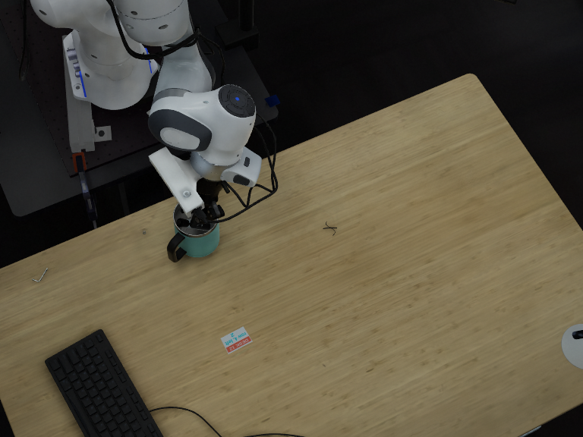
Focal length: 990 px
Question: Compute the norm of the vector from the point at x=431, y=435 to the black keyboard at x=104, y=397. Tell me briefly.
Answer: I'd say 2.1 feet.

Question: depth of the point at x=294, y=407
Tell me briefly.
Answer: That's 6.3 feet.

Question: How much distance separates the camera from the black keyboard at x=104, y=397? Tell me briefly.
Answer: It's about 6.2 feet away.

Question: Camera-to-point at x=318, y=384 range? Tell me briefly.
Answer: Depth: 6.4 feet.

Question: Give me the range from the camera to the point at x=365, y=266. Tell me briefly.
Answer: Roughly 6.7 feet.

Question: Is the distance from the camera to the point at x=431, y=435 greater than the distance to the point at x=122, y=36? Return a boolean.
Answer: True

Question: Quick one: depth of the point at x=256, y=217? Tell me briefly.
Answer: It's roughly 6.9 feet from the lens.

